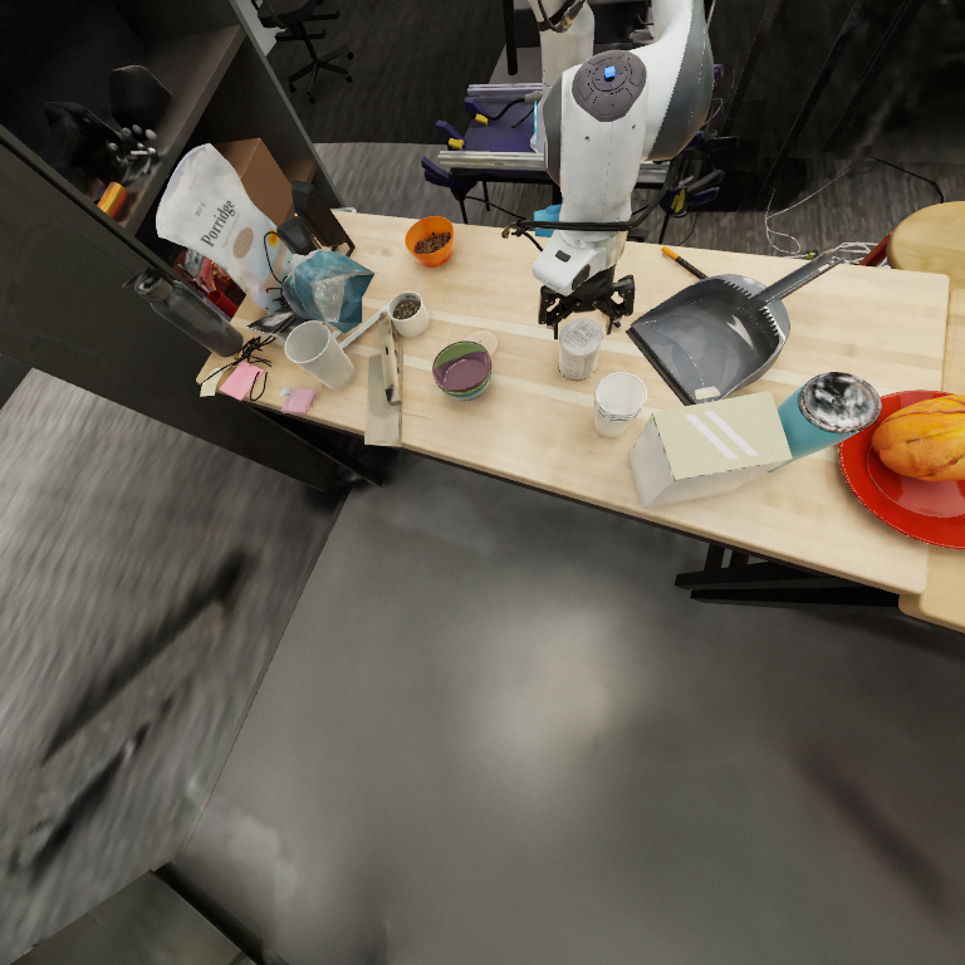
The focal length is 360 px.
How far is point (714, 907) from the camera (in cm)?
115.8
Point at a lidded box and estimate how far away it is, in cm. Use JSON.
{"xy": [724, 430], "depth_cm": 48.9}
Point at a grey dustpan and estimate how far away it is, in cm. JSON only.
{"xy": [713, 334], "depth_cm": 69.5}
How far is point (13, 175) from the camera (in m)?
0.753
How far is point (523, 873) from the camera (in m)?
1.282
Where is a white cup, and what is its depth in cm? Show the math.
Location: (329, 361)
Opposite edges: (309, 373), (334, 338)
Size in the image = √((334 − 309)² + (373 − 338)²) = 43 px
Physical size ≈ 8.9 cm
Depth = focal length × physical size ÷ size in the image = 360 × 8.9 ÷ 43 = 74.5 cm
